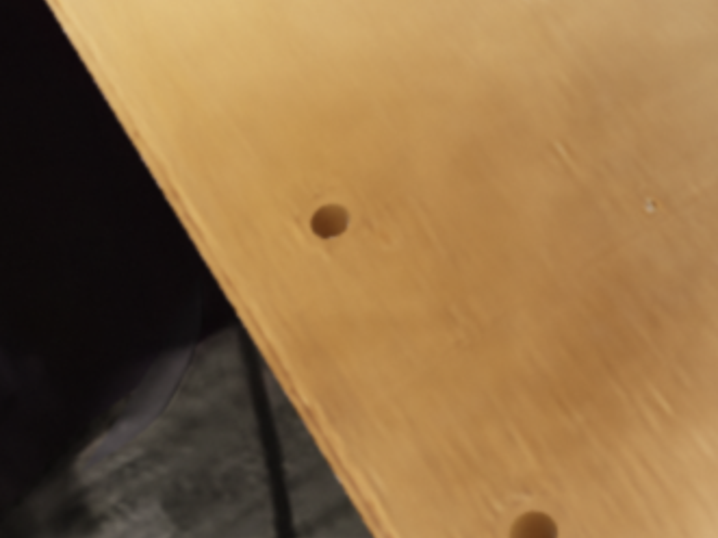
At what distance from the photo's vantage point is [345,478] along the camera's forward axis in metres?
0.34

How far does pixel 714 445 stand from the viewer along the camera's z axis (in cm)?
32.6

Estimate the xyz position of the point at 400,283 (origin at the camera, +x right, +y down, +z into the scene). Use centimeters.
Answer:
(0.8, 0.3, 35.9)

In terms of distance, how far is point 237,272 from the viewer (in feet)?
1.21

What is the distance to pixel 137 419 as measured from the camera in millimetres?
1372

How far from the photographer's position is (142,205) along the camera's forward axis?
124.8 cm

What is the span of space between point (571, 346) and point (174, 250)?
38.33 inches

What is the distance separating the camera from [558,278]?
0.35 metres

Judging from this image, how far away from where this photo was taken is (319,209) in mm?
373

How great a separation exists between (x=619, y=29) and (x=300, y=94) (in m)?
0.07

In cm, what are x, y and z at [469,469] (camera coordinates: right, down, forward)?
(2.0, 3.6, 33.5)

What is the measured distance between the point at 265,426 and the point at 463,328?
3.315 feet

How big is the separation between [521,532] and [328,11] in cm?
12.9

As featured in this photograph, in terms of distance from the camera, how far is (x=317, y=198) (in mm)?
374

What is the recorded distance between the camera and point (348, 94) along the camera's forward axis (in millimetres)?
386

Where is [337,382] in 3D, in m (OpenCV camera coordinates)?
(-0.004, 0.022, 0.351)
